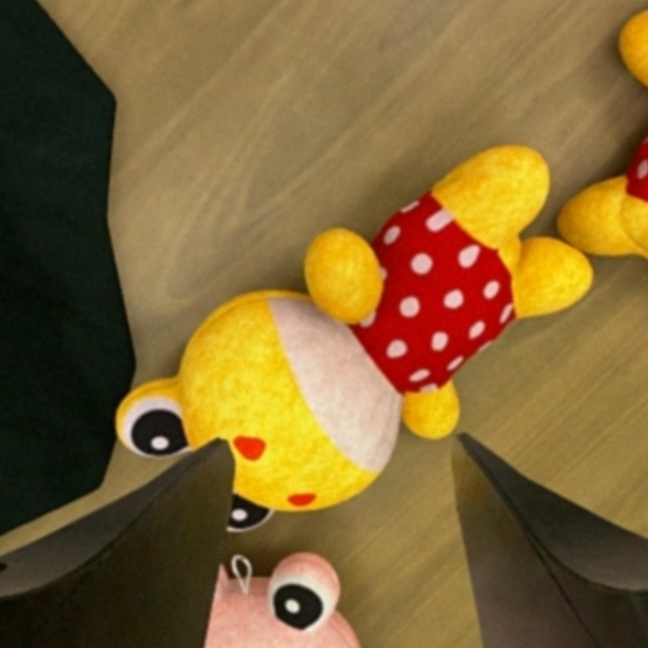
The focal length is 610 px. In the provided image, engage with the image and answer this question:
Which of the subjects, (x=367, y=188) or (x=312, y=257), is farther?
(x=367, y=188)

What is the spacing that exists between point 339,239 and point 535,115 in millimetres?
136

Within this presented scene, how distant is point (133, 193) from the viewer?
0.296m

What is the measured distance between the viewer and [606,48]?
0.284m

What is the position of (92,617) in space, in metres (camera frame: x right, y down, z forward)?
(-0.030, 0.038, 0.080)

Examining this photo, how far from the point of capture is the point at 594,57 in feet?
0.936

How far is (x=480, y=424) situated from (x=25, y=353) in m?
0.235

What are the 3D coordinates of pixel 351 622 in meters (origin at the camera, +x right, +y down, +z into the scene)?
(0.017, 0.181, 0.361)

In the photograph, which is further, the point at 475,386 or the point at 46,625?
the point at 475,386

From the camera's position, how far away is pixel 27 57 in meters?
0.275

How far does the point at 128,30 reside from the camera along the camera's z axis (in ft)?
0.914

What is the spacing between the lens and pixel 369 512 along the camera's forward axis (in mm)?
342

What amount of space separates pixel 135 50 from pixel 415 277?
0.160 metres

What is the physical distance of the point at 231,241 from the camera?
30.2cm

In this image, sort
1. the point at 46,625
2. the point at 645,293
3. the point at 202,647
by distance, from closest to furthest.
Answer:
the point at 46,625 < the point at 202,647 < the point at 645,293

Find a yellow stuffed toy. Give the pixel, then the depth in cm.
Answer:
[305, 383], 23.7 cm

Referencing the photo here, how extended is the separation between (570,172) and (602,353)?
3.86 inches

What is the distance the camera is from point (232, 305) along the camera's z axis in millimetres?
257
